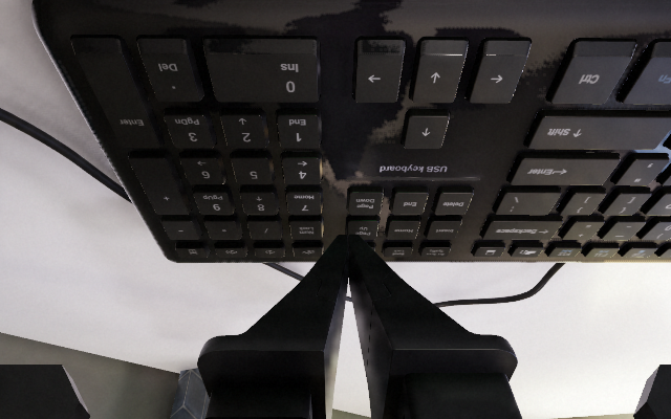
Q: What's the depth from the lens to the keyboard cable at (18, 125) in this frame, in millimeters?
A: 138mm
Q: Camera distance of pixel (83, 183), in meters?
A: 0.190m
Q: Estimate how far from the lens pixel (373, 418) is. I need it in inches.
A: 4.6in
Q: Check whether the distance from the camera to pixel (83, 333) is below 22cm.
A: no
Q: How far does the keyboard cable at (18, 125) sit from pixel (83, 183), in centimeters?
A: 5.5cm
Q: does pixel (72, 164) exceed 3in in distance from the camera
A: yes
